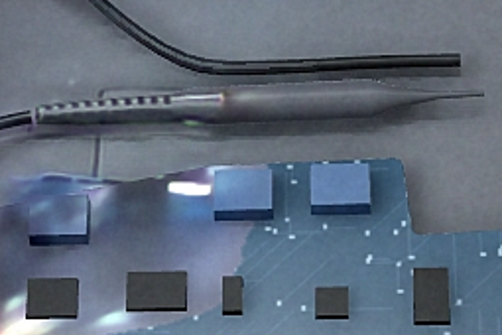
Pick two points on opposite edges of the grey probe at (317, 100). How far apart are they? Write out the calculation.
Physical span: about 11.4 cm
Edge pixels: (35, 116), (483, 92)
Apparent span = sqrt((483 - 35)^2 + (116 - 92)^2) = 449 px
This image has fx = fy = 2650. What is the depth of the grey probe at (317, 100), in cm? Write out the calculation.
Depth = focal length * physical span / apparent span = 2650 * 11.4 / 449 = 67.3 cm
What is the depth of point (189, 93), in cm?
67.1
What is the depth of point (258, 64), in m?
0.680
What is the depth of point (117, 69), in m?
0.690
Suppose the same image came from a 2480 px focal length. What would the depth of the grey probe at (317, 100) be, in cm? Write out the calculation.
Depth = focal length * physical span / apparent span = 2480 * 11.4 / 449 = 63.0 cm
